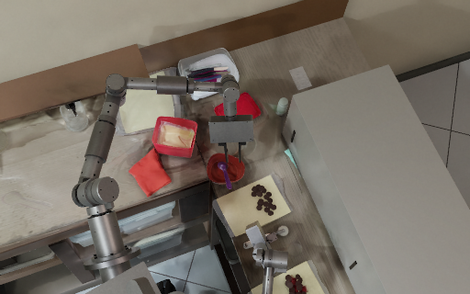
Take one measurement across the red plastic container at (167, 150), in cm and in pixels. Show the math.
Physical size ≈ 14.7 cm
Edge pixels: (170, 155), (177, 117)
Size in pixels = √((177 − 170)² + (155 − 117)²) = 39 px
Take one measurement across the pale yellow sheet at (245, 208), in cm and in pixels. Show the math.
Physical size ≈ 26.2 cm
Edge pixels: (220, 220), (283, 192)
Size in pixels = √((283 − 220)² + (220 − 192)²) = 69 px
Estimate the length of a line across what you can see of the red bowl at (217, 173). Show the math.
Physical size ≈ 11.3 cm
Edge pixels: (216, 153), (216, 183)
Size in pixels = 183 − 153 = 30 px
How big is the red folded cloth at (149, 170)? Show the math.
Physical size ≈ 13.2 cm
Edge pixels: (141, 159), (162, 187)
Size in pixels = √((162 − 141)² + (187 − 159)²) = 35 px
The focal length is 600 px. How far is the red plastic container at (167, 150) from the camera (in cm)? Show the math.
Depth = focal length × physical size ÷ size in pixels = 600 × 14.7 ÷ 39 = 226.2 cm
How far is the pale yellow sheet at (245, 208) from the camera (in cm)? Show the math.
Depth = focal length × physical size ÷ size in pixels = 600 × 26.2 ÷ 69 = 227.8 cm
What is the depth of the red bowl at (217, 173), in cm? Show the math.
Depth = focal length × physical size ÷ size in pixels = 600 × 11.3 ÷ 30 = 226.0 cm
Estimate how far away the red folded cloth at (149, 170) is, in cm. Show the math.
Depth = focal length × physical size ÷ size in pixels = 600 × 13.2 ÷ 35 = 226.3 cm
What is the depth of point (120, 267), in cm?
171.2
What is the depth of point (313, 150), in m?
2.08
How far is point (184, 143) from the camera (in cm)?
229.4
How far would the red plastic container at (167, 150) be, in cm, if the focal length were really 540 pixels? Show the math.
Depth = focal length × physical size ÷ size in pixels = 540 × 14.7 ÷ 39 = 203.5 cm
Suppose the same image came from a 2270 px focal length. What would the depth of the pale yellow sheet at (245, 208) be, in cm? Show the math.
Depth = focal length × physical size ÷ size in pixels = 2270 × 26.2 ÷ 69 = 861.9 cm
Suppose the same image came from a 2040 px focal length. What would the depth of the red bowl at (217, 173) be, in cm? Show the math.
Depth = focal length × physical size ÷ size in pixels = 2040 × 11.3 ÷ 30 = 768.4 cm
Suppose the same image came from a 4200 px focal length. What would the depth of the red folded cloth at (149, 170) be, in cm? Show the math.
Depth = focal length × physical size ÷ size in pixels = 4200 × 13.2 ÷ 35 = 1584.0 cm
